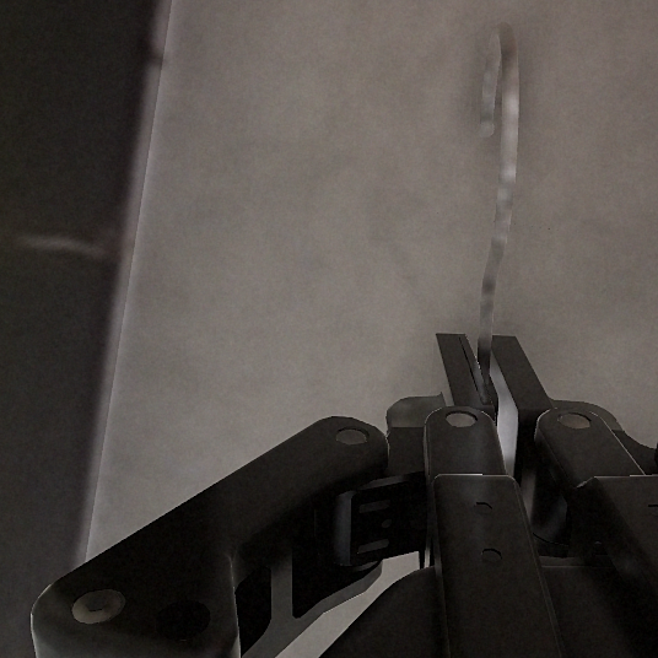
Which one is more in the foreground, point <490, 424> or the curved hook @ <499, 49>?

point <490, 424>

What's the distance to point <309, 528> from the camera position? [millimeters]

129mm

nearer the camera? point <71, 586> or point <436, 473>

point <71, 586>

